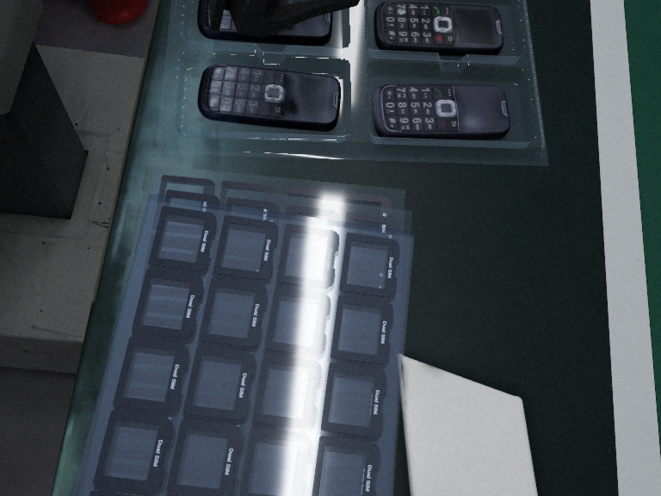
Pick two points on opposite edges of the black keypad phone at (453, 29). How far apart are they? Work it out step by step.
True size ≈ 12.1 cm
Edge pixels: (373, 25), (503, 32)
Apparent size = √((503 - 373)² + (32 - 25)²) = 130 px
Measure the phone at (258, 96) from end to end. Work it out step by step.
True size ≈ 12.0 cm
Edge pixels: (198, 90), (339, 105)
Apparent size = √((339 - 198)² + (105 - 90)²) = 142 px
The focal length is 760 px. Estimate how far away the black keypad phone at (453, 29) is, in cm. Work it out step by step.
Depth = focal length × true size / apparent size = 760 × 12.1 / 130 = 70.7 cm
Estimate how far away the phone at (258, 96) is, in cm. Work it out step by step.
Depth = focal length × true size / apparent size = 760 × 12.0 / 142 = 64.2 cm
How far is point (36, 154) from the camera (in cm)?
99.5
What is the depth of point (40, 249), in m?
1.123
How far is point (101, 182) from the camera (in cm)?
117.9
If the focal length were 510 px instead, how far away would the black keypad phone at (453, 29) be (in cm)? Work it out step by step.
Depth = focal length × true size / apparent size = 510 × 12.1 / 130 = 47.5 cm
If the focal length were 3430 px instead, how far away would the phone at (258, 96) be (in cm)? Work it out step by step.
Depth = focal length × true size / apparent size = 3430 × 12.0 / 142 = 289.9 cm
